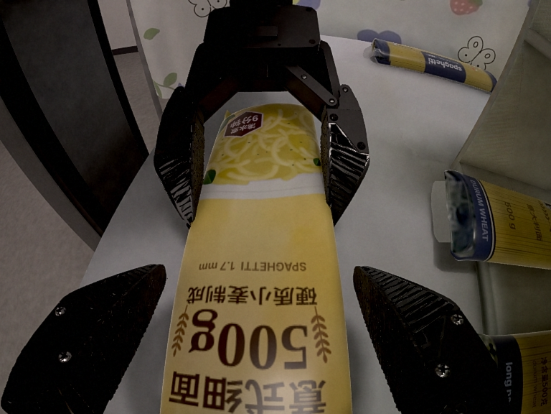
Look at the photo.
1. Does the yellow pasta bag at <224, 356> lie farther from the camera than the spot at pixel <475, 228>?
No
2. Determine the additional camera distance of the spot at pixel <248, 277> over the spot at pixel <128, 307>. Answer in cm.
3.2 cm
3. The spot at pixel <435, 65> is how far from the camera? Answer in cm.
38.8 cm
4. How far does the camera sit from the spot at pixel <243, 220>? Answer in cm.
14.4 cm
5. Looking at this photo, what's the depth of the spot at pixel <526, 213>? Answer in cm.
16.8 cm
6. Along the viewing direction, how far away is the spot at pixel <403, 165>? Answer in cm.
25.9 cm
